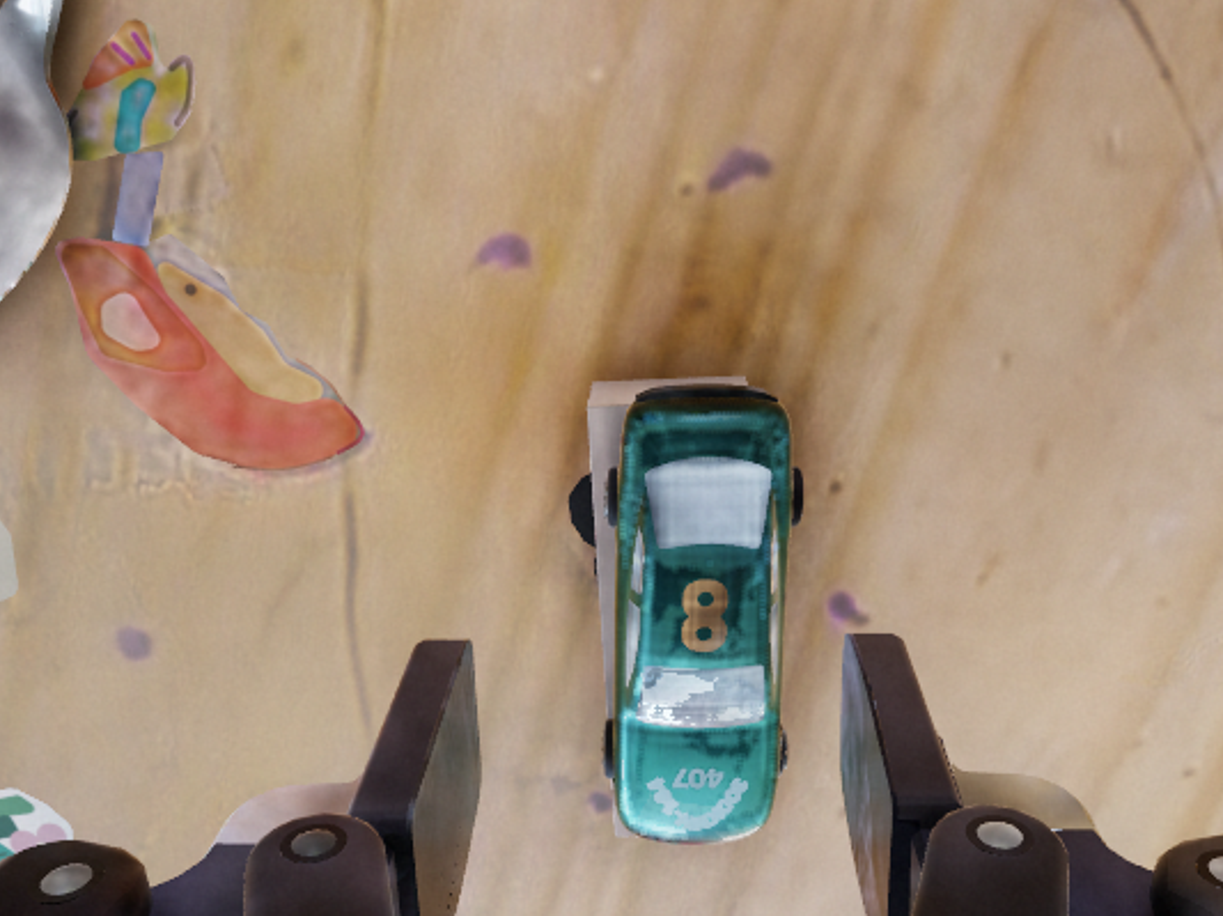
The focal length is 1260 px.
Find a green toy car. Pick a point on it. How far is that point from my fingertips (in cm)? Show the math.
Where the fingertips would meet: at (665, 703), depth ≈ 15.7 cm
Green toy car: at (684, 467), depth ≈ 17.7 cm
Ahead = object depth − fingertip depth = 17.7 − 15.7 = 2.0 cm
Right of the fingertips ≈ 0.2 cm
Down from the fingertips ≈ -2.9 cm
Straight-line distance = √(ahead² + right² + down²) = √(2.0² + 0.2² + (-2.9)²) = 3.5 cm
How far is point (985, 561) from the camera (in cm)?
21.2
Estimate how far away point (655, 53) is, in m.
0.187
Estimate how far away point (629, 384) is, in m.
0.199
